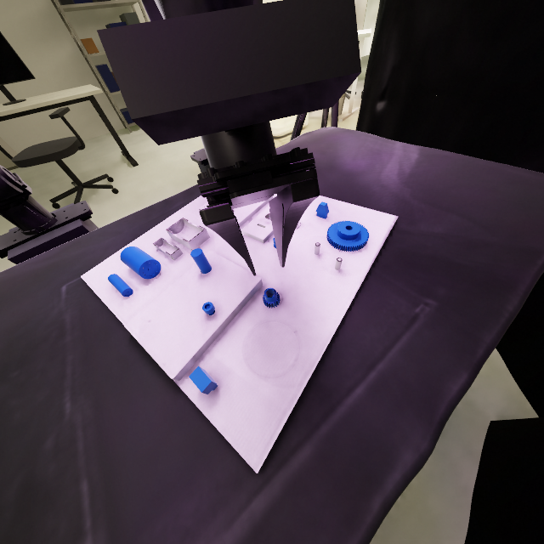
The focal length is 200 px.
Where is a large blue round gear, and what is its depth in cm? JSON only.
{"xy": [345, 240], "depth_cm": 29.6}
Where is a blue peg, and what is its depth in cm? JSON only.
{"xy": [201, 264], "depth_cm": 26.9}
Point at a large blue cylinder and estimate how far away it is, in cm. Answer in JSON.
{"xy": [132, 257], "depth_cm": 29.4}
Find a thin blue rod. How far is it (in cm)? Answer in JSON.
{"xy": [121, 286], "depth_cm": 28.5}
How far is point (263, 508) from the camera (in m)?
0.15
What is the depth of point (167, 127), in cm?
8.1
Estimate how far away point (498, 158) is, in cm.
71.0
